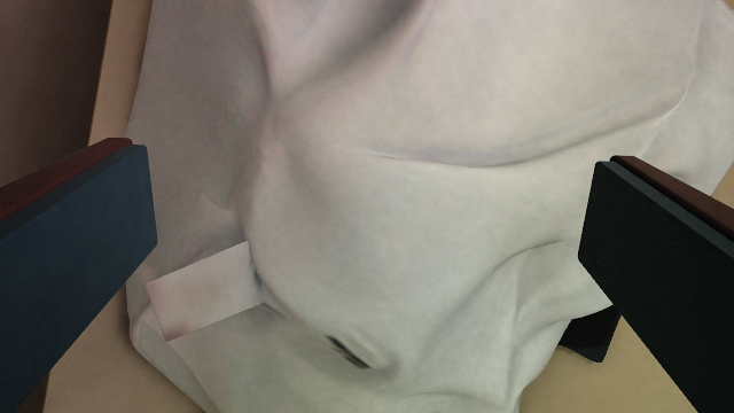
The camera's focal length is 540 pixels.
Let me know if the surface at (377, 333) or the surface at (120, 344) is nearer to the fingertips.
the surface at (377, 333)

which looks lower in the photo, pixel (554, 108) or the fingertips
the fingertips

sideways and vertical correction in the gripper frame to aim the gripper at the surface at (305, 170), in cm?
left by 2.5 cm, then down by 2.8 cm

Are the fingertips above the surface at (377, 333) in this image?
yes

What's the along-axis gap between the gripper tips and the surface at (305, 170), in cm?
~9.4 cm

